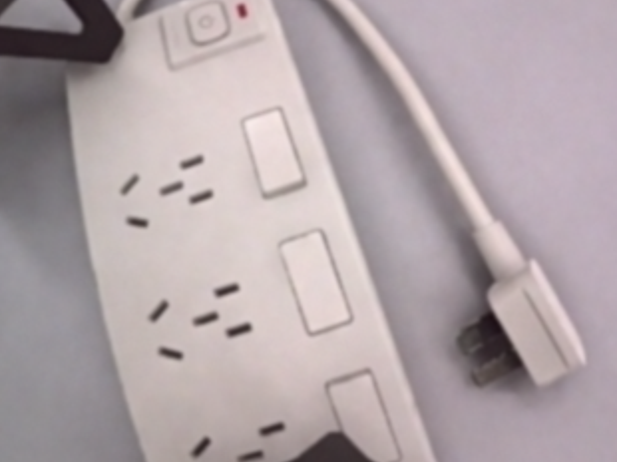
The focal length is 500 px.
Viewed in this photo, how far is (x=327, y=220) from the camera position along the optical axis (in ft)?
0.49

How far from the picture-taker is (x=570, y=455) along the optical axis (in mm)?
149

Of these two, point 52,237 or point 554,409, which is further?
point 52,237

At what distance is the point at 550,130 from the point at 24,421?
0.24 metres

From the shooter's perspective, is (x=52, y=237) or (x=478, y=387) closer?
(x=478, y=387)

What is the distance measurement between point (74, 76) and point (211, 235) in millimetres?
89

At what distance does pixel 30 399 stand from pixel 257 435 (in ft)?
0.34

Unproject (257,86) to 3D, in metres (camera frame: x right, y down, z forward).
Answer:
(-0.018, -0.049, 0.164)

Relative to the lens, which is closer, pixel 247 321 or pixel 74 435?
pixel 247 321

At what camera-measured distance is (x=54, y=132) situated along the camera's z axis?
0.20 meters

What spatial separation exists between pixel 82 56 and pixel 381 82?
0.11m

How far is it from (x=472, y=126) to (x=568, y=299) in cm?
7.4

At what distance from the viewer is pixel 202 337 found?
14.6cm

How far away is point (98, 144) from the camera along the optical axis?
0.17 metres

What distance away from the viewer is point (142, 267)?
0.15 m

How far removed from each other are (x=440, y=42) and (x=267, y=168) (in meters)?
0.10

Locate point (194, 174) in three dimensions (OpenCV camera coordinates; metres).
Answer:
(-0.037, -0.018, 0.158)

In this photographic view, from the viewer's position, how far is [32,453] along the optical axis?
6.56 inches

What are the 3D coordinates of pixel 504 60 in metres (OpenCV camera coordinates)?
(0.079, -0.071, 0.186)

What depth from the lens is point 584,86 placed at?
0.592 ft

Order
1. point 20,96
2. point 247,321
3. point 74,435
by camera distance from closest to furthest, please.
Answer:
1. point 247,321
2. point 74,435
3. point 20,96

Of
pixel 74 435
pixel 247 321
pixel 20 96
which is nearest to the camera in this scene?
pixel 247 321

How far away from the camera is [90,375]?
172mm
